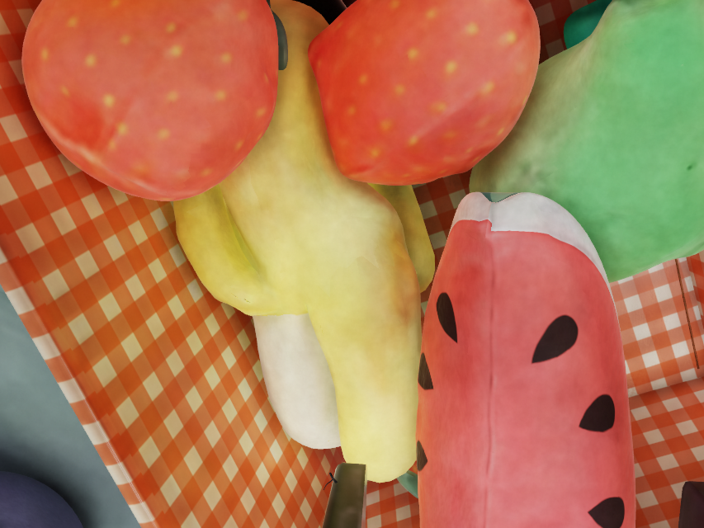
farther one between pixel (x=365, y=460) and the watermelon toy near (x=553, y=398): pixel (x=365, y=460)
depth reading for pixel (x=432, y=366): 160 mm
pixel (x=193, y=202) camera distance: 179 mm
shallower of pixel (x=469, y=473) and pixel (x=668, y=506): pixel (x=469, y=473)
the plush strawberry near (x=434, y=90) distance from viewpoint: 141 mm
